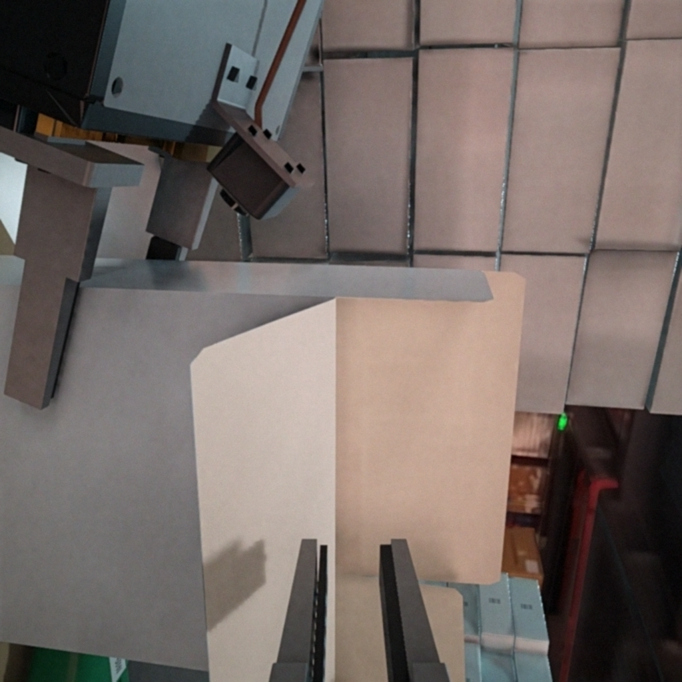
Question: Find the distance between the box at (471, 86) and point (421, 339).
Answer: 24.9 centimetres

Question: Given 20 centimetres, is the box at (471, 86) nearer the camera than that?
Answer: no

Question: Point (251, 65) is how far from point (675, 268)?
Answer: 37.7 centimetres

